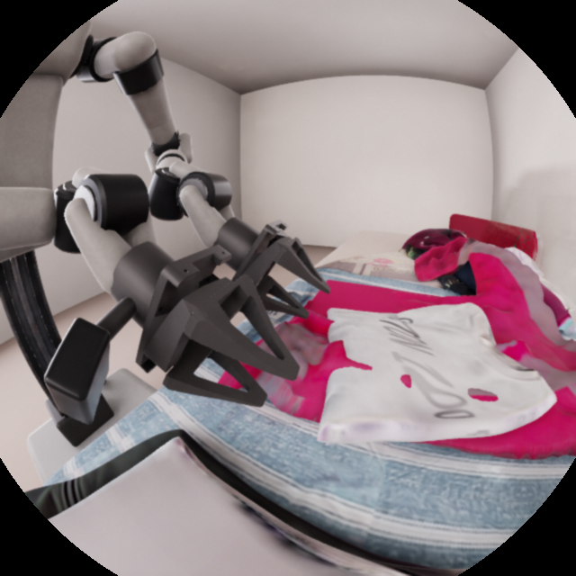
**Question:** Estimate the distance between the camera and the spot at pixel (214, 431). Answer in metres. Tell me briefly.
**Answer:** About 0.200 m from the camera.

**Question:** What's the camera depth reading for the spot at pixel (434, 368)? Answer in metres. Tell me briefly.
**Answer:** 0.207 m from the camera.

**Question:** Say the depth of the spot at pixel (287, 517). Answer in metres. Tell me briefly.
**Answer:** Close to 0.103 m.

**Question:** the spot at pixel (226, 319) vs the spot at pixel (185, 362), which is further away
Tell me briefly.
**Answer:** I think the spot at pixel (185, 362).

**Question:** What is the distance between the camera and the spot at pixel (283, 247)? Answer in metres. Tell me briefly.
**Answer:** Looks like 0.233 m.

